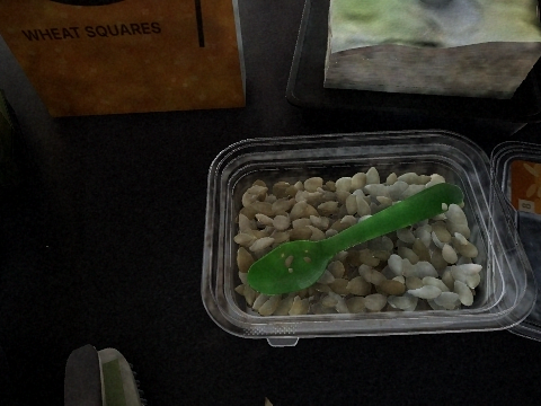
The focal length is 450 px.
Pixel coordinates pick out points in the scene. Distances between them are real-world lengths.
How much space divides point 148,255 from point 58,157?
143 mm

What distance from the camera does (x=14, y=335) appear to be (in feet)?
1.024

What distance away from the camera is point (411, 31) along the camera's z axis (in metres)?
0.351

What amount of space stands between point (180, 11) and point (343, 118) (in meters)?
0.163

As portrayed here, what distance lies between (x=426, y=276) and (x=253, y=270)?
108mm

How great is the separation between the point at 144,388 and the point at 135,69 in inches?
10.24

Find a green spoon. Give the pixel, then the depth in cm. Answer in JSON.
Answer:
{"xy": [393, 217], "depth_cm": 29.2}

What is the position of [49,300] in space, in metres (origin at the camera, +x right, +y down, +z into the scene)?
(-0.163, 0.072, 0.326)

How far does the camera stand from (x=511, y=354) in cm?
29.1

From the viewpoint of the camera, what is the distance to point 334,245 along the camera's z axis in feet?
0.919

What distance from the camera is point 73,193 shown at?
0.380m

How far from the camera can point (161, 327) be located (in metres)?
0.311

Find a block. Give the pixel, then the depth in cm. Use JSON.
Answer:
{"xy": [434, 90], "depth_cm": 38.1}

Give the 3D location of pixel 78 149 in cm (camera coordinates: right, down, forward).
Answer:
(-17.7, -4.9, 40.9)

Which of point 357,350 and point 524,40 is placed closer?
point 357,350

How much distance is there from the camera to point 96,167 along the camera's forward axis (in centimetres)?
39.5

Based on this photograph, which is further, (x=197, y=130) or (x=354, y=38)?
(x=197, y=130)

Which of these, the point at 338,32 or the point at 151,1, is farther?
the point at 338,32

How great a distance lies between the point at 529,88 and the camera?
1.261 feet
